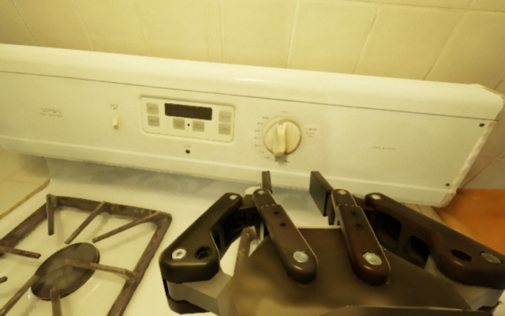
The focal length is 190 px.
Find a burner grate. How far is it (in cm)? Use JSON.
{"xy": [47, 208], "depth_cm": 33.7}
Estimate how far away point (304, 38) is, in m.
0.288
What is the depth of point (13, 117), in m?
0.298
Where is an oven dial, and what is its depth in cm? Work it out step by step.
Pixel: (285, 140)
Edges: (262, 137), (302, 137)
Apparent size = 302 - 262 = 40 px
Real size ≈ 5.4 cm
Depth = focal length × real size / apparent size = 190 × 5.4 / 40 = 25.6 cm
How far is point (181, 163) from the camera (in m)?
0.299
